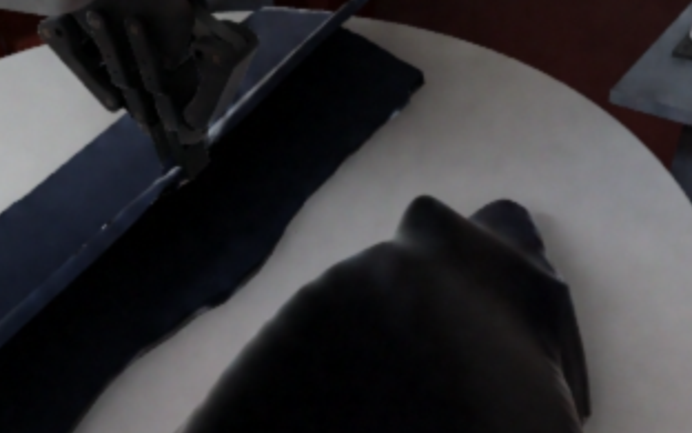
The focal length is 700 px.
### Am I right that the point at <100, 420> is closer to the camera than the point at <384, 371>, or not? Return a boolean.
False

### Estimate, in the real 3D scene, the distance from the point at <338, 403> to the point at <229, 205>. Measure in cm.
33.5

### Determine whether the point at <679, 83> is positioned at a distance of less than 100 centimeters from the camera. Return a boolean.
True

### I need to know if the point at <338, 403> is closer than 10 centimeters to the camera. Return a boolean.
False

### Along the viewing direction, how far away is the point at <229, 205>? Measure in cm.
53.0

